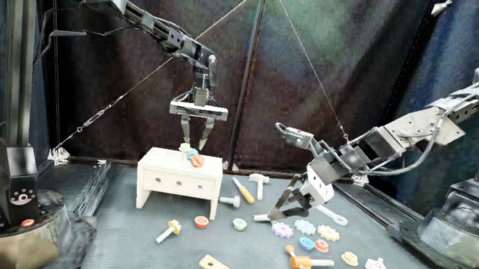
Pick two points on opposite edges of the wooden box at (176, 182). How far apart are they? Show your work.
Actual size ≈ 20.5 cm
Endpoints: (137, 176), (219, 189)
Apparent size = √((219 − 137)² + (189 − 176)²) = 83 px
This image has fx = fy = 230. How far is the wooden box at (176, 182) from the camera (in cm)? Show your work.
Depth = focal length × actual size ÷ apparent size = 230 × 20.5 ÷ 83 = 56.8 cm
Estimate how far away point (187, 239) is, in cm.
50.5
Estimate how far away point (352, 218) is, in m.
0.710
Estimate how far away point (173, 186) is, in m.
0.564
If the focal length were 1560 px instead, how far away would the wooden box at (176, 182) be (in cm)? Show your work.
Depth = focal length × actual size ÷ apparent size = 1560 × 20.5 ÷ 83 = 385.3 cm
